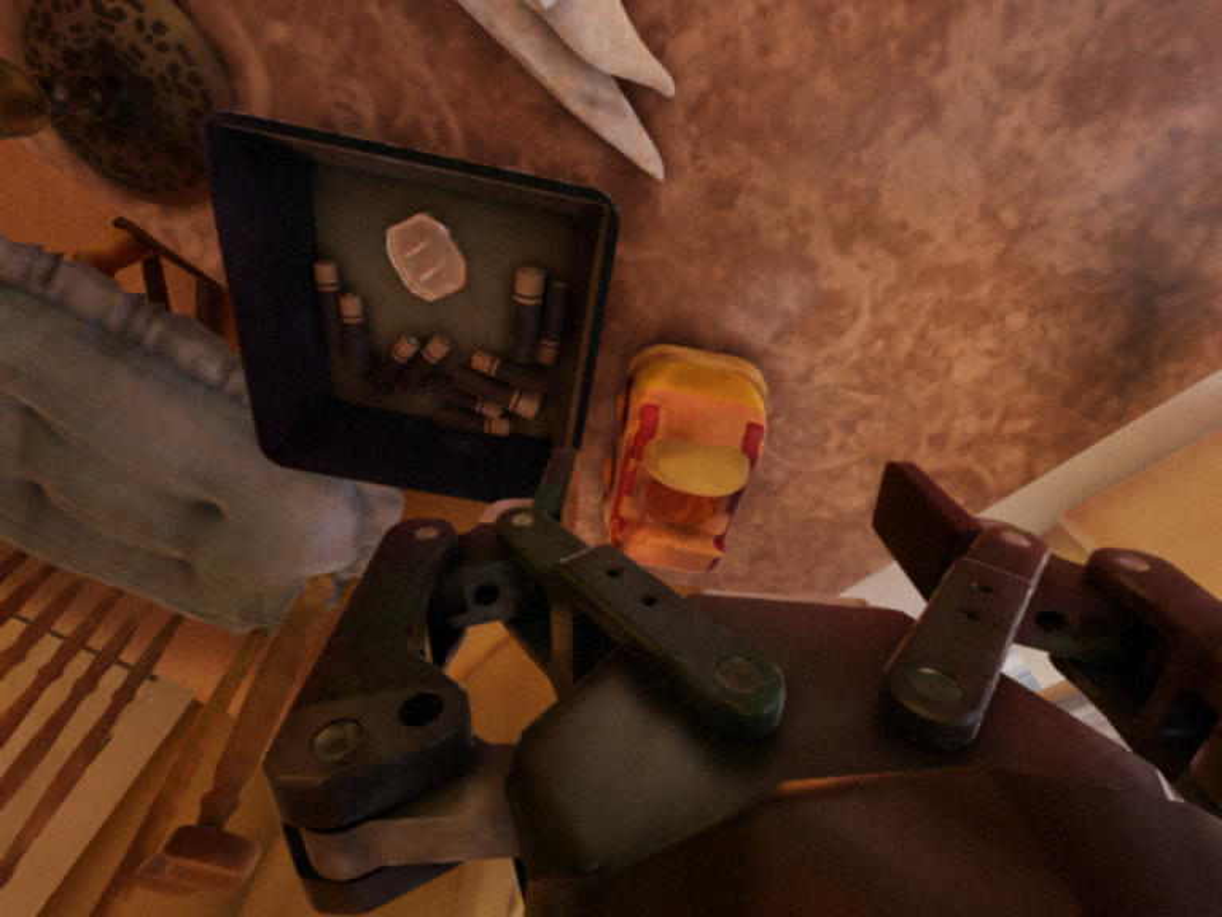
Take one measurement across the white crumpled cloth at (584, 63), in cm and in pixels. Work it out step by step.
Real size ≈ 4.1 cm
Edges: (553, 96), (628, 19)
Size in the image = √((628 − 553)² + (96 − 19)²) = 107 px
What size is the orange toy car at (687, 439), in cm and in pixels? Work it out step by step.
Real size ≈ 12.4 cm
Edges: (662, 568), (705, 351)
Size in the image = √((705 − 662)² + (568 − 351)²) = 221 px
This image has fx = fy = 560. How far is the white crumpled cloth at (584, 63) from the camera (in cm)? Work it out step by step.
Distance from the camera = focal length × real size ÷ size in the image = 560 × 4.1 ÷ 107 = 21.5 cm
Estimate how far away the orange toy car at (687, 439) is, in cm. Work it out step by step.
Distance from the camera = focal length × real size ÷ size in the image = 560 × 12.4 ÷ 221 = 31.4 cm
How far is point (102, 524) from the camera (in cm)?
55.7
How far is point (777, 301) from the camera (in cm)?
30.1
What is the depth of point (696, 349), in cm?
31.8
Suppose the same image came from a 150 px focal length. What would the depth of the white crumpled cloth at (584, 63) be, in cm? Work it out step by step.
Distance from the camera = focal length × real size ÷ size in the image = 150 × 4.1 ÷ 107 = 5.7 cm
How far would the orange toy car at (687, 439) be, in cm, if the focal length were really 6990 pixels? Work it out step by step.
Distance from the camera = focal length × real size ÷ size in the image = 6990 × 12.4 ÷ 221 = 392.2 cm
